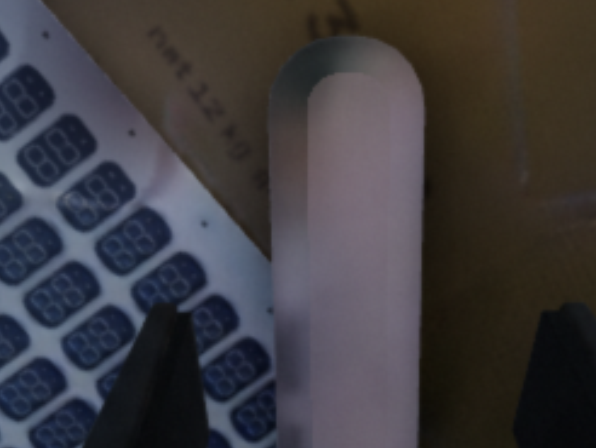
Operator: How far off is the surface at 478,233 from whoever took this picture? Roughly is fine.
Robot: Around 14 cm
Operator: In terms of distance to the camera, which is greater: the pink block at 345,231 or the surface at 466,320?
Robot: The surface at 466,320
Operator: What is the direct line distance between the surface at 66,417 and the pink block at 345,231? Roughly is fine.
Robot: Around 9 cm
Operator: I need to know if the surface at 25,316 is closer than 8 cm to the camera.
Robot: No
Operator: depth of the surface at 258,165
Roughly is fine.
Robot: Around 14 cm
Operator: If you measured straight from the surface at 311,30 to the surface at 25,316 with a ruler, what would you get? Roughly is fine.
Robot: Around 9 cm
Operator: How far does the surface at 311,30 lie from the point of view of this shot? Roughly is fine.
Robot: Around 13 cm
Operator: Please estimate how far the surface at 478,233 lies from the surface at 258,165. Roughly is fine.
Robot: Around 5 cm
